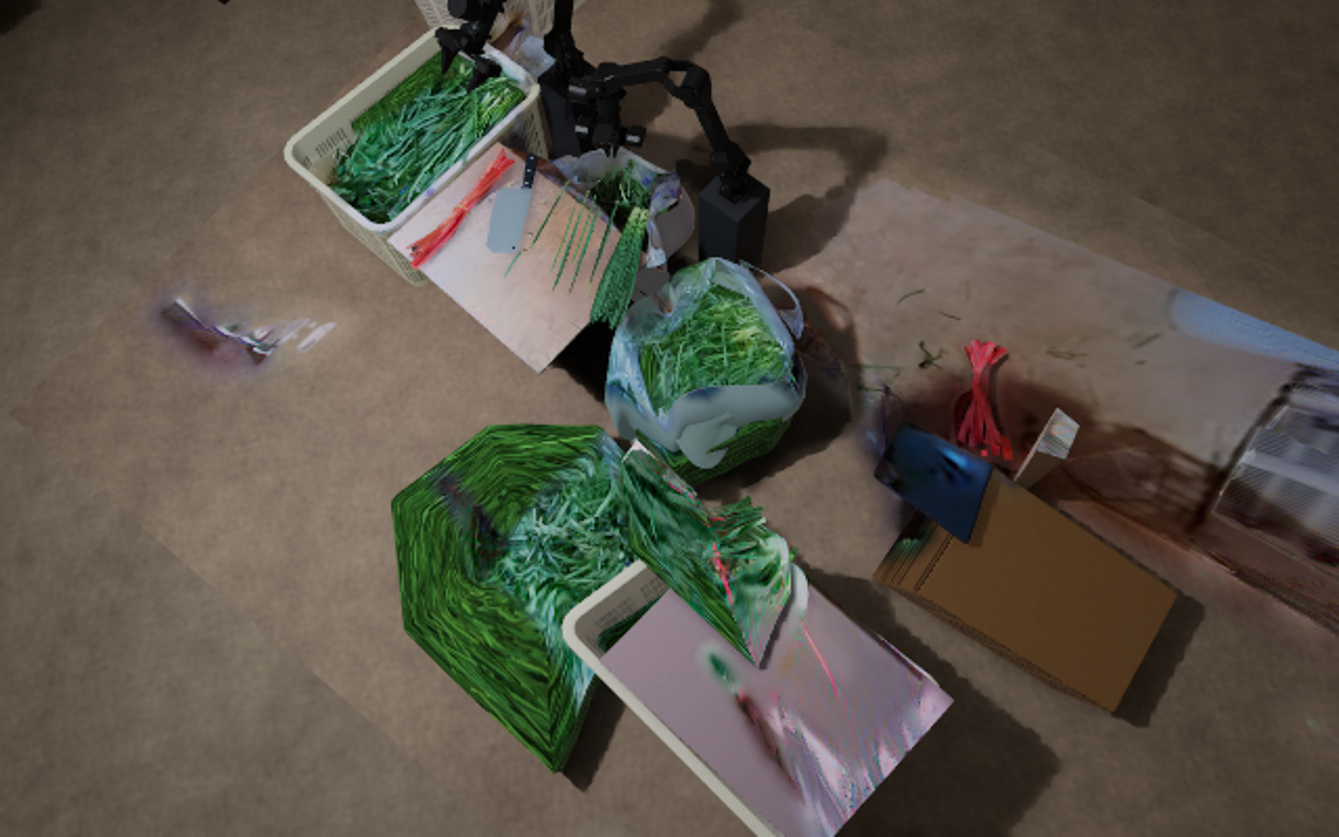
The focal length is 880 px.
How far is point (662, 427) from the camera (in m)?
2.225
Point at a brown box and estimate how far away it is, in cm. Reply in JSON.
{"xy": [1078, 605], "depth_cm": 222.0}
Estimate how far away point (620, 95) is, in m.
2.209
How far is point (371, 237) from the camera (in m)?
2.608
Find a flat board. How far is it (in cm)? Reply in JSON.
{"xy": [858, 722], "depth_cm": 188.0}
